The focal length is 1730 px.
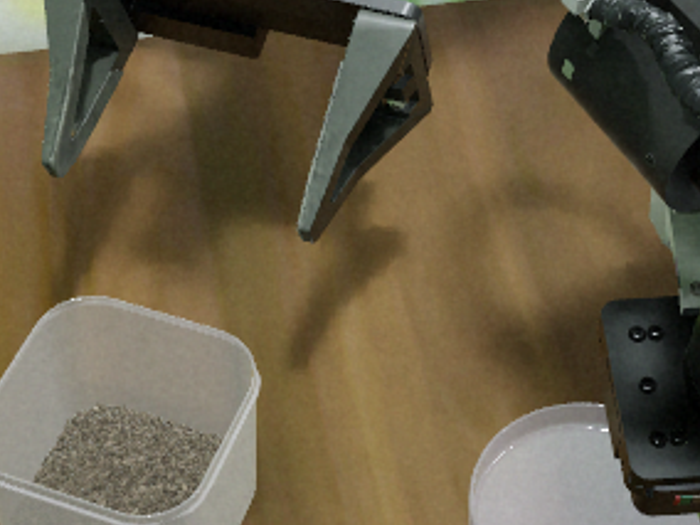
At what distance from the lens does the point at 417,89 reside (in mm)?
621

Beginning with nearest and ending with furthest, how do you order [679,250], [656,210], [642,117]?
[642,117]
[679,250]
[656,210]

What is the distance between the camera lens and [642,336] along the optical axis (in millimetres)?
569

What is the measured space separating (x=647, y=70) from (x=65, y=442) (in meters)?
0.279

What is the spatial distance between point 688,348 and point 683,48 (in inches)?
5.62

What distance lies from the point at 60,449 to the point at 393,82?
0.190 m

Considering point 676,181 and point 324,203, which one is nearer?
point 676,181

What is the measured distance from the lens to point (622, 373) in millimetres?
564

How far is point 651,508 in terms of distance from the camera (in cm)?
56.0

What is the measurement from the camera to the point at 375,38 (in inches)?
23.06

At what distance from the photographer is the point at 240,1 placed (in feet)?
2.022

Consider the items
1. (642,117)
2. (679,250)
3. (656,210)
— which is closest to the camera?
(642,117)

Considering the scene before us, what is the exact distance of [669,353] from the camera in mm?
568

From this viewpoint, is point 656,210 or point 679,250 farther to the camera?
point 656,210

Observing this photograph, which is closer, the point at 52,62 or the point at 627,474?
the point at 627,474

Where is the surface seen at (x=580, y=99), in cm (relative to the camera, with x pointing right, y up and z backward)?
(7.0, 4.9, -52.7)

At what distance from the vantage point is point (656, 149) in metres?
0.502

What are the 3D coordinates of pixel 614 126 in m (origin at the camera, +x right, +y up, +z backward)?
(0.078, 0.040, -0.515)

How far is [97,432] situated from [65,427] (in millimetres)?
13

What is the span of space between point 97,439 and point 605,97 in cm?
25.2

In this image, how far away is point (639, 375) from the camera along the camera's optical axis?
0.563 metres

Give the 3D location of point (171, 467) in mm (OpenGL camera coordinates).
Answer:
(-67, -77, -650)
